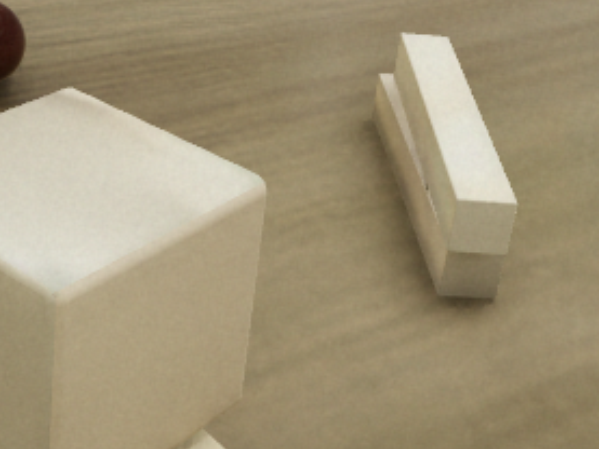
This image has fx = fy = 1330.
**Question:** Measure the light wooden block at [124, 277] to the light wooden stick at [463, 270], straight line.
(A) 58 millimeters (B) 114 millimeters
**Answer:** B

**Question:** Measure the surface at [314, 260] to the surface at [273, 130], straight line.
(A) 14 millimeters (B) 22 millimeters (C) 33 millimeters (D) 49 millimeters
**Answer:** D

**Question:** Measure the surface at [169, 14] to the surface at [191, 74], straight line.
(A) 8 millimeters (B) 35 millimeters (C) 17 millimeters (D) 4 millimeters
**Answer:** B

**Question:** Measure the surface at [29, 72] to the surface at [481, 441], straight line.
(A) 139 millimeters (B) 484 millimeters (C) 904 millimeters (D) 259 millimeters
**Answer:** A

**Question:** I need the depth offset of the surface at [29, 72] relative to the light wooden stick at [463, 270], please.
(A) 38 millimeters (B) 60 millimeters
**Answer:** B

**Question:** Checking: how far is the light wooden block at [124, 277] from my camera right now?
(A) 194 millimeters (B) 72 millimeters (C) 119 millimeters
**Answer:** C

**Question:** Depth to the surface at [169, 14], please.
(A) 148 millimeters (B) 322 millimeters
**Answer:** B

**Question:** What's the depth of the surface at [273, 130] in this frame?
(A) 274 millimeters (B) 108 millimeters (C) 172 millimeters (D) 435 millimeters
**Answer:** A

